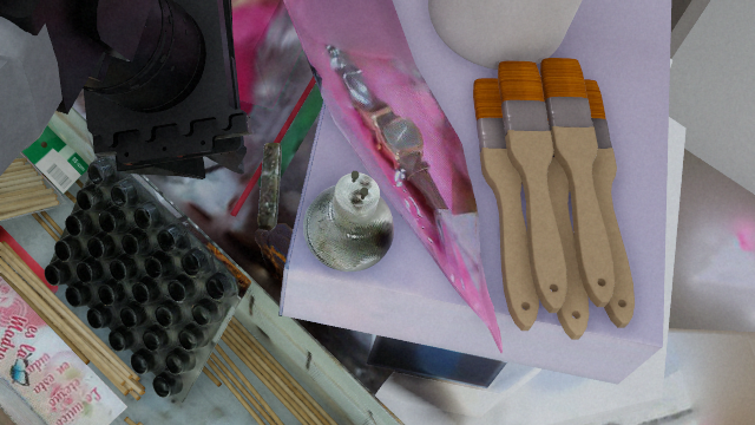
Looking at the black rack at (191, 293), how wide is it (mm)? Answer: 128
